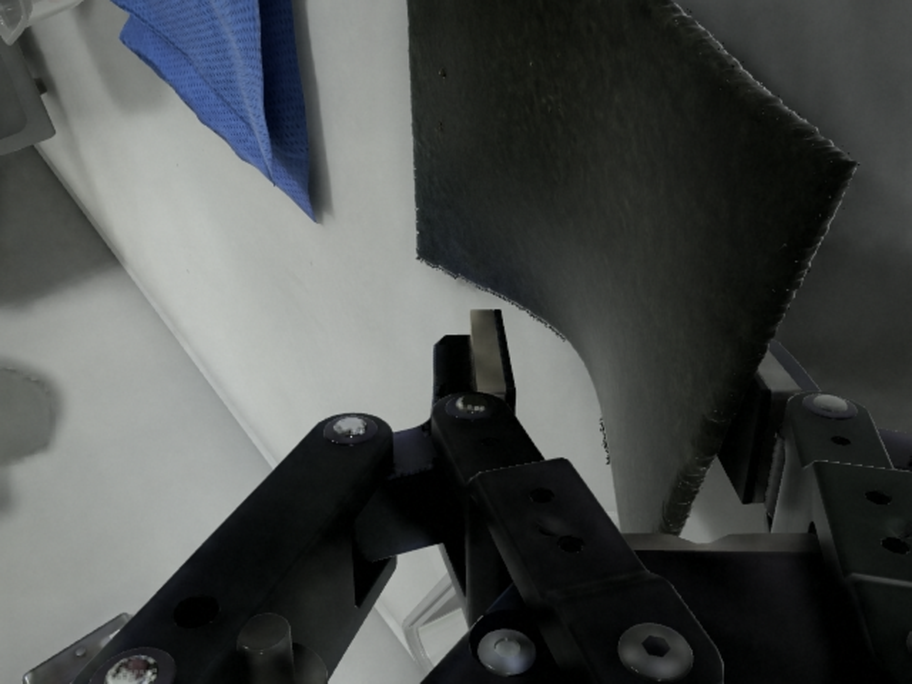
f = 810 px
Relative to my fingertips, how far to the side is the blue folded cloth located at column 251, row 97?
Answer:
left by 11.1cm
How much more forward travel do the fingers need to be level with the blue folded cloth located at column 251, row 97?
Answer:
18.7cm
